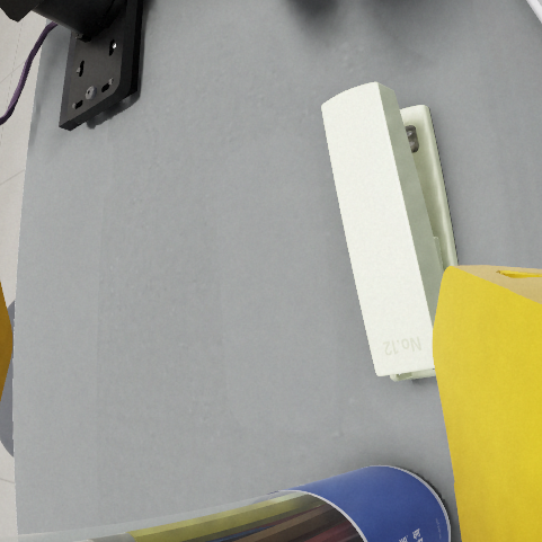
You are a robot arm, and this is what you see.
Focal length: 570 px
[INFO] the spot at pixel (495,118) distance from viewpoint: 229 mm.
[INFO] spatial distance the light green stapler at (370,150) to the spot at pixel (436,177): 43 mm.
[INFO] the spot at pixel (101,338) vs the light green stapler at (370,150) closest: The light green stapler at (370,150).
[INFO] farther target (the spot at pixel (436,177), the spot at pixel (92,165)): The spot at pixel (92,165).
[INFO] the spot at pixel (113,464) camera range: 349 mm.
[INFO] the spot at pixel (92,165) distance from the spot at pixel (178,469): 236 mm.
[INFO] depth to the spot at pixel (86,20): 395 mm.
